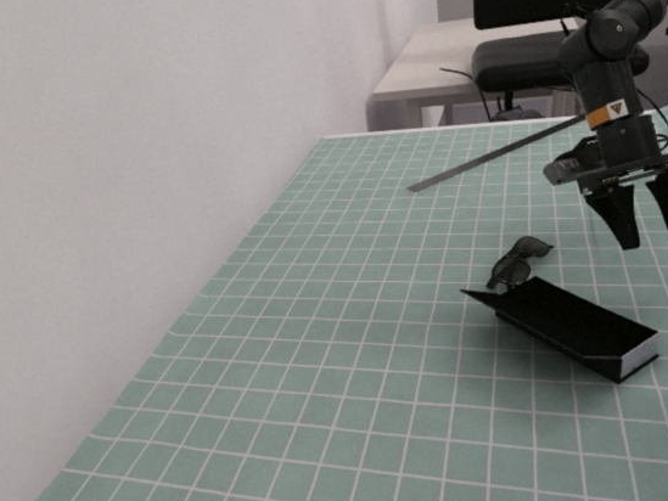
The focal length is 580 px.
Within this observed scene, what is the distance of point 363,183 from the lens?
3.862 ft

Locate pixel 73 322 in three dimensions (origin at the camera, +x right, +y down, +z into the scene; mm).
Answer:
(-287, 80, 629)

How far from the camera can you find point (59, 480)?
594mm

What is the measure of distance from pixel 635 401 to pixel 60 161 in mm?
638

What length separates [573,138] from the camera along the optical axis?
3.969 feet

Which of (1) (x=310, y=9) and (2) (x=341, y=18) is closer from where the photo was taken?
(1) (x=310, y=9)

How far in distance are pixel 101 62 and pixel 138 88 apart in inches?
2.80

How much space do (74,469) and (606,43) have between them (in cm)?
73.8

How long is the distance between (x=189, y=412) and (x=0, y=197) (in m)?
0.302

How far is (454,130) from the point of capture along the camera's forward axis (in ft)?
4.487

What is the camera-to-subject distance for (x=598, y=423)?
0.559 meters

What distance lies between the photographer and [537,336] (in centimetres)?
67.6

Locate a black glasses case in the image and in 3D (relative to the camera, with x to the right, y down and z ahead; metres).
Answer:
[591, 345], at (0.260, 0.097, 0.595)

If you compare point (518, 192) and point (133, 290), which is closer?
point (133, 290)

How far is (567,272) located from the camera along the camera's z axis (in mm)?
789

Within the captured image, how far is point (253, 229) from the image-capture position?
3.491 feet

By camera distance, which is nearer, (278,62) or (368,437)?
(368,437)

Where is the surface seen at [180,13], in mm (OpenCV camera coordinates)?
(-224, -345, 851)

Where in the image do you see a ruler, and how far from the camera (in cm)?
(432, 181), 112.1 cm
